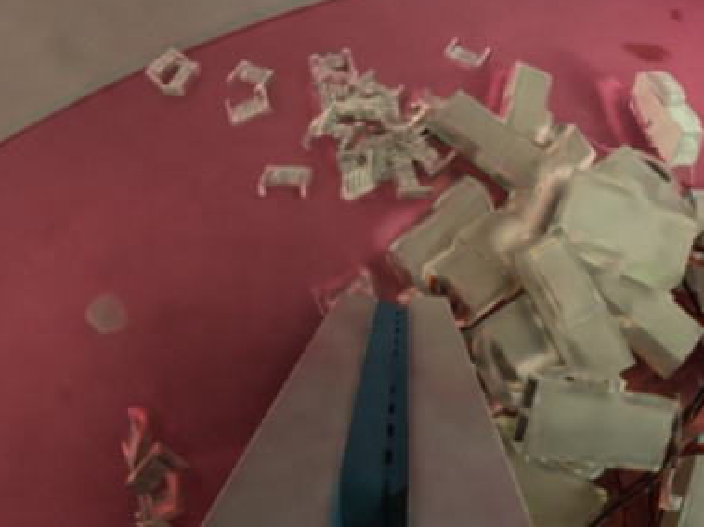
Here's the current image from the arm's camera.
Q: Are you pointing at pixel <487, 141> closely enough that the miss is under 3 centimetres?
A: no
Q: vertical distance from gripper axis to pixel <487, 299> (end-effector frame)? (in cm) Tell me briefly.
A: I'd say 0.8 centimetres up.
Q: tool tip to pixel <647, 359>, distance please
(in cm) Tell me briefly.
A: It measures 5.2 centimetres.
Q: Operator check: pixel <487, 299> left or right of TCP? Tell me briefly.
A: I'm going with right.
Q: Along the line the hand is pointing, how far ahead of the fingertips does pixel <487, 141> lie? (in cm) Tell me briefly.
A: Roughly 3.1 centimetres.
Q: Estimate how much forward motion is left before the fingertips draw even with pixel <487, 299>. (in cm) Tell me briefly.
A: About 1.2 centimetres.
